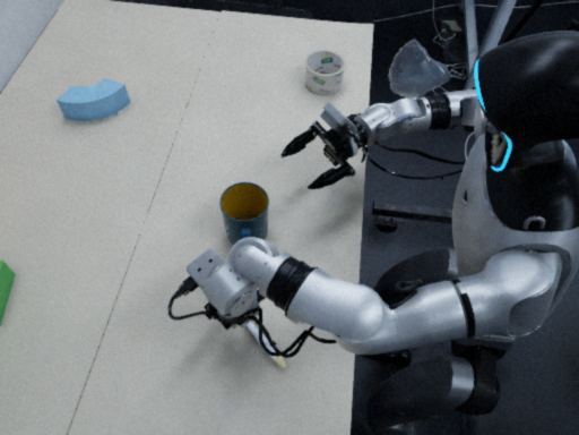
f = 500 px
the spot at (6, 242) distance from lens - 34.5in.
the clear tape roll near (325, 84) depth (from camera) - 42.7in.
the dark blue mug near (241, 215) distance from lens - 36.0in.
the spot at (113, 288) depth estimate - 32.7in.
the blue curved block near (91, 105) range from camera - 40.2in.
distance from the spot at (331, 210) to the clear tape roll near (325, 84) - 12.4in.
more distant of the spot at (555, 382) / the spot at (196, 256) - The spot at (555, 382).
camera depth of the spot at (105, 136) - 40.4in.
